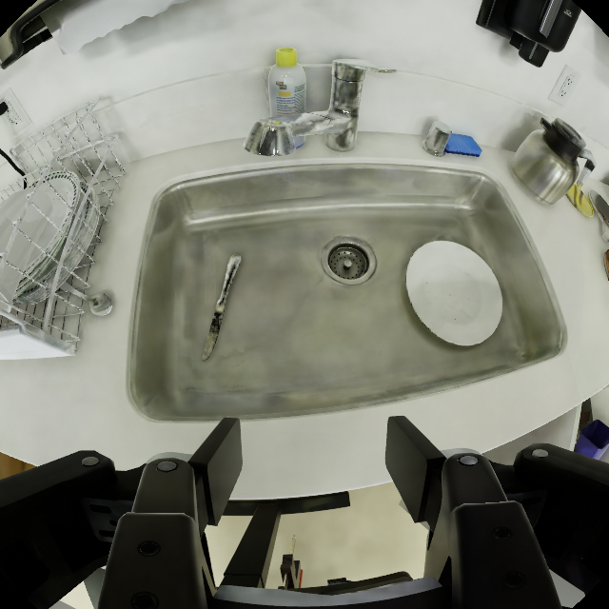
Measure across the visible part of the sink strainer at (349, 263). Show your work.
Actual size ≈ 7.9 cm
Opposite edges: (329, 263), (366, 263)
Apparent size = 366 − 329 = 37 px
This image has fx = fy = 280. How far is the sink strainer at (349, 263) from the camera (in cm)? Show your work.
Distance from the camera = focal length × actual size ÷ apparent size = 280 × 7.9 ÷ 37 = 59.8 cm
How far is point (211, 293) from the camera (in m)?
0.52
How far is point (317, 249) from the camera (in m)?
0.56
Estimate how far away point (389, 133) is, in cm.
50.8
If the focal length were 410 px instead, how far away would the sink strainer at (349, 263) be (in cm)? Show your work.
Distance from the camera = focal length × actual size ÷ apparent size = 410 × 7.9 ÷ 37 = 87.5 cm
